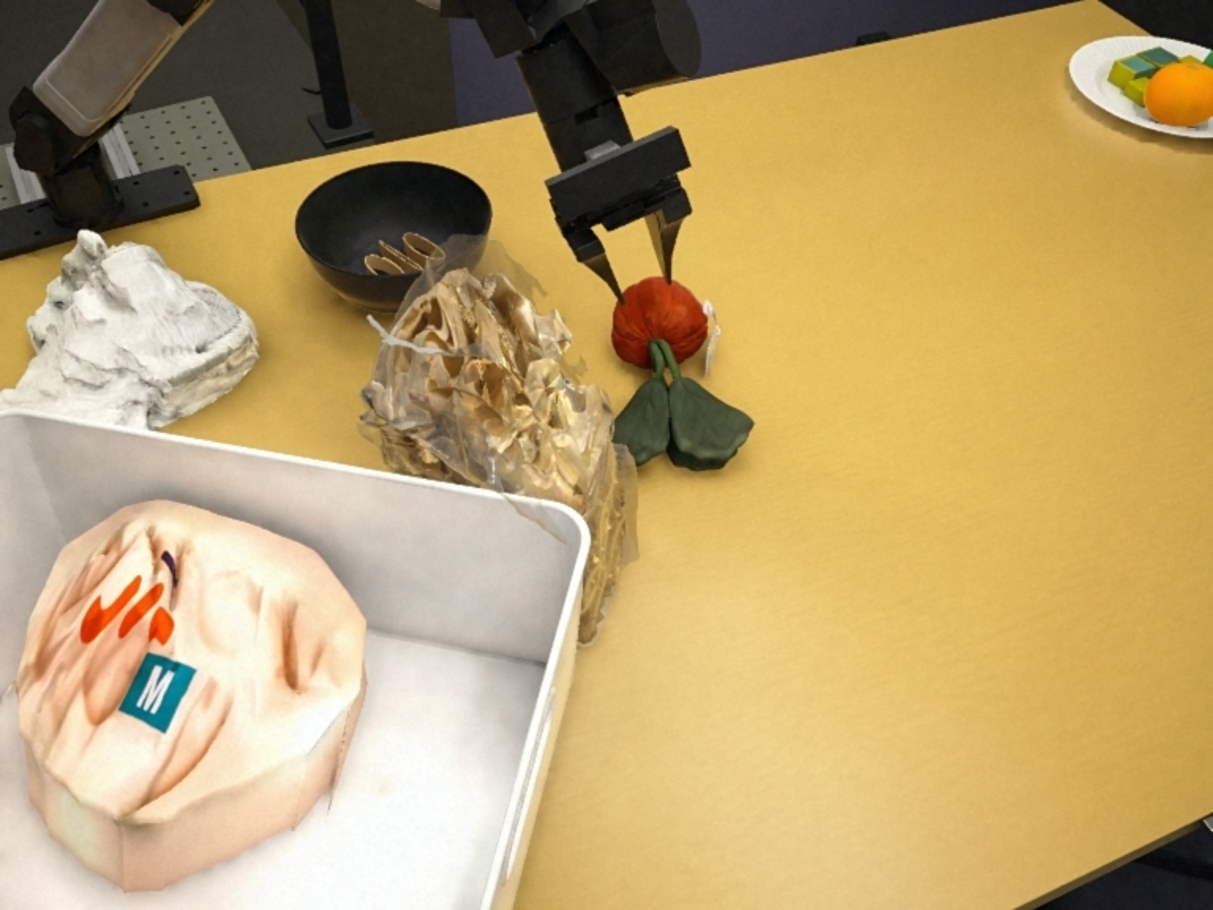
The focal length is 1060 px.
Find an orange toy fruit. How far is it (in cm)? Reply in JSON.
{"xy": [1188, 97], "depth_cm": 113.2}
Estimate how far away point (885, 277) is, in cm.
100.0
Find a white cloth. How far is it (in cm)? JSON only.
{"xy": [199, 346], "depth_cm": 85.4}
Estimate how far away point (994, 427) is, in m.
0.873
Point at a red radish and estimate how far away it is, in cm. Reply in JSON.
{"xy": [681, 409], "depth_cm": 83.8}
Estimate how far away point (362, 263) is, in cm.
98.8
